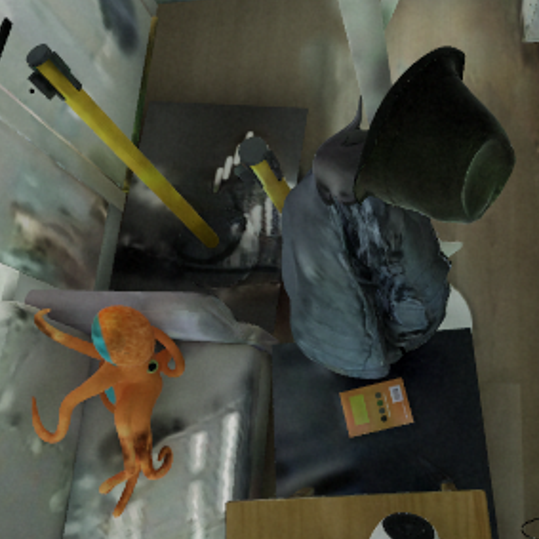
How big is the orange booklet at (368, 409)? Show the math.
Actual span ≈ 18.8 cm
Endpoints: (345, 415), (407, 399)
Span in the image = √((407 − 345)² + (415 − 399)²) = 64 px
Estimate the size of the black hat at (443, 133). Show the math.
Actual span ≈ 19.4 cm
Endpoints: (423, 215), (464, 53)
Span in the image = √((464 − 423)² + (215 − 53)²) = 167 px
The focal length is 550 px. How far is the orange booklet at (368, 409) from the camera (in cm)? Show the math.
Distance from the camera = focal length × actual span / span in the image = 550 × 18.8 / 64 = 161.6 cm
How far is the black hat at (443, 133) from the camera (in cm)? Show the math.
Distance from the camera = focal length × actual span / span in the image = 550 × 19.4 / 167 = 63.9 cm
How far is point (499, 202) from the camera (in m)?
2.116
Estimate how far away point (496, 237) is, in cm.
208.4
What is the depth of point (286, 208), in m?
0.891
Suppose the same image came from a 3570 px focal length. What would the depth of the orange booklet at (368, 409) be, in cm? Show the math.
Distance from the camera = focal length × actual span / span in the image = 3570 × 18.8 / 64 = 1048.7 cm
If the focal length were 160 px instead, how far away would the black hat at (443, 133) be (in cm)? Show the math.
Distance from the camera = focal length × actual span / span in the image = 160 × 19.4 / 167 = 18.6 cm
